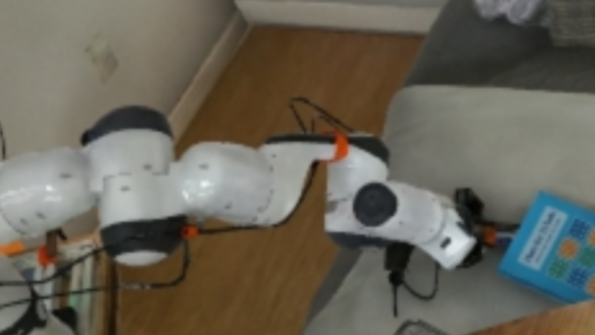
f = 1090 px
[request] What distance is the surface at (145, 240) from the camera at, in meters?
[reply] 1.42 m.
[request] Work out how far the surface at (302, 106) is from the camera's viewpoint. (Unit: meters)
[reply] 3.33 m.
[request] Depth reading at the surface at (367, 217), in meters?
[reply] 1.61 m.
